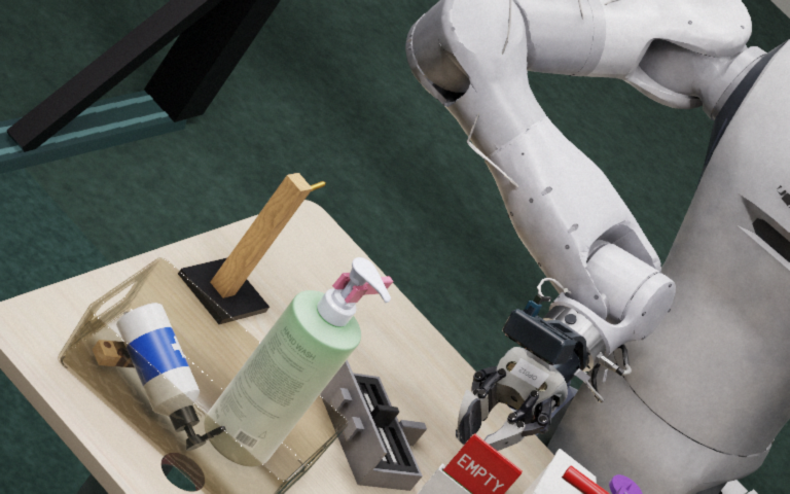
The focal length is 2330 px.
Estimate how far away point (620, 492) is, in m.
2.15
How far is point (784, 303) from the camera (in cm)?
252.6
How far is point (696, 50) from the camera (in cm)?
257.8
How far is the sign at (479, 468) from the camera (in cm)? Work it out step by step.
Real size ≈ 6.0 cm
Opposite edges: (458, 451), (506, 490)
Size in the image = √((506 − 458)² + (490 − 451)²) = 62 px
Distance from the camera = focal length × real size / size in the image = 2330 × 6.0 / 62 = 225.5 cm
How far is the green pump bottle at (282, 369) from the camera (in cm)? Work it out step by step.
Real size ≈ 7.7 cm
Opposite edges: (255, 348), (317, 397)
Size in the image = √((317 − 255)² + (397 − 348)²) = 79 px
Distance from the camera = focal length × real size / size in the image = 2330 × 7.7 / 79 = 227.1 cm
